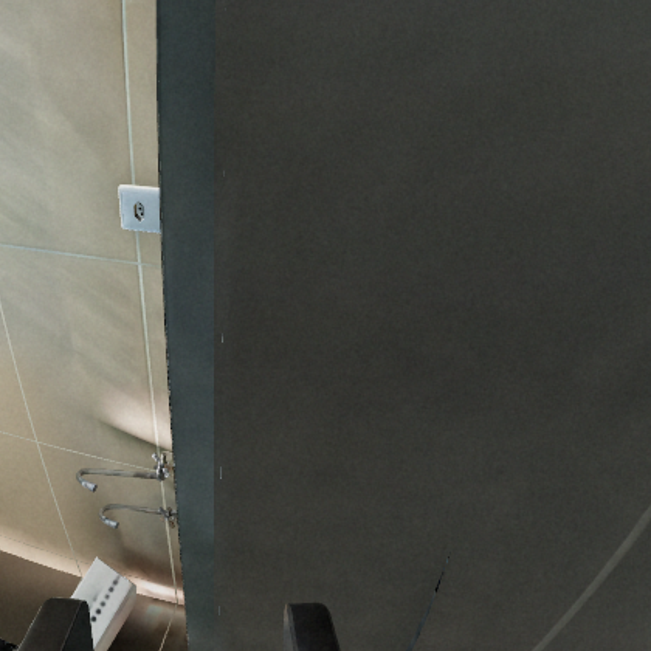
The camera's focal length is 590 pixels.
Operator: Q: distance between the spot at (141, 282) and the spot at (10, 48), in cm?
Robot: Roughly 47.9 centimeters in a straight line.
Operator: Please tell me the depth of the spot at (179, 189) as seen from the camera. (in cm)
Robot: Depth: 8.6 centimeters.
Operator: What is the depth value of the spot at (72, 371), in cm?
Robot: 118.7 centimeters or so.
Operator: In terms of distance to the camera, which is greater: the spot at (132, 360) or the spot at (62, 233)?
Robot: The spot at (132, 360) is the farther one.
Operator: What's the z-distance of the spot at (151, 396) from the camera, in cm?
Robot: That's 119.6 centimeters.
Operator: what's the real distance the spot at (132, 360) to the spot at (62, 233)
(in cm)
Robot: About 29.8 centimeters.
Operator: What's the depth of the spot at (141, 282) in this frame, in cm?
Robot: That's 103.4 centimeters.
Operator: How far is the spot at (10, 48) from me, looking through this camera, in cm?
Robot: Approximately 79.5 centimeters.
